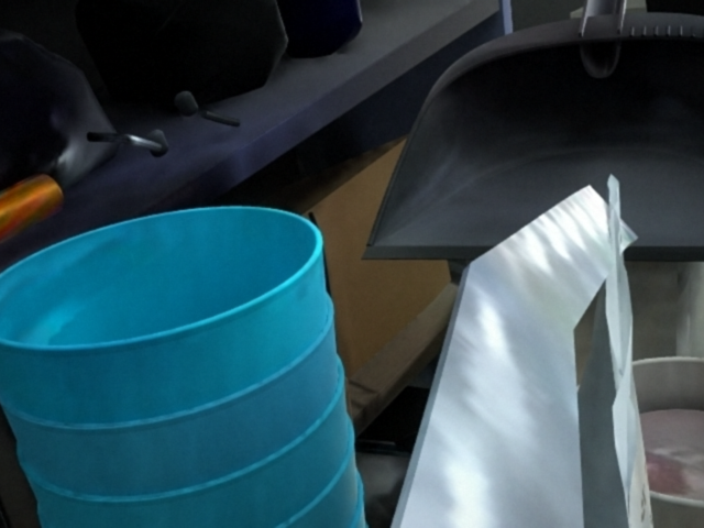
- Quick one: depth of the blue cup @ column 276, row 421? Don't use digits.
- Seventeen centimetres.
- Is the point at column 132, row 201 or the point at column 317, row 100 the nearer one?
- The point at column 132, row 201.
- In this picture, how far from the camera is the point at column 619, row 111? Don't use digits.
- Fifty-six centimetres.
- Could you tell me how far apart the blue cup @ column 276, row 421 and the point at column 222, row 13 really are? Don't use digits.
- Seventy-nine centimetres.
- Which is closer to the camera if you compare the point at column 222, row 13 and the point at column 138, row 179?
- The point at column 138, row 179.
